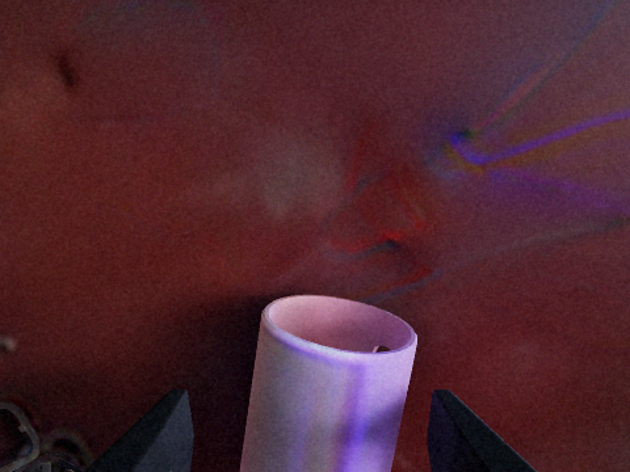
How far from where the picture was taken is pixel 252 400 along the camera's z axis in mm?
106

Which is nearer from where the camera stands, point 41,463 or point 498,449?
point 498,449

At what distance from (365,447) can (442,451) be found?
0.044 ft

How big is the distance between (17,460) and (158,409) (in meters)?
0.07

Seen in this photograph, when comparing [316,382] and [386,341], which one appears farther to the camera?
[386,341]

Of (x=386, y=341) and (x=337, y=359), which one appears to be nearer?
(x=337, y=359)

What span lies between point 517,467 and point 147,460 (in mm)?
52

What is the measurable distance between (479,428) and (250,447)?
4.5cm

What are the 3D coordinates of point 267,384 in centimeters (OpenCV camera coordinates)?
(-0.9, 2.8, 10.1)

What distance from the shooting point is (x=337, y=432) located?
0.10 m

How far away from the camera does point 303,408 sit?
0.316 feet

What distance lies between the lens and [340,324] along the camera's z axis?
0.12 metres

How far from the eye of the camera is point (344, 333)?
0.12m

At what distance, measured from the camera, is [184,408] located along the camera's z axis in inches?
3.97

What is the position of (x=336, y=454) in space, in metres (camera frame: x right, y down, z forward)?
(0.004, 0.039, 0.097)

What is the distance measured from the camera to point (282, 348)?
0.10 metres

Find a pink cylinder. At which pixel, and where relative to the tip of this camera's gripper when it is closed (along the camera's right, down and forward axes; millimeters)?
(326, 366), offset (3, -12, -12)

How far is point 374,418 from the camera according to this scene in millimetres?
98
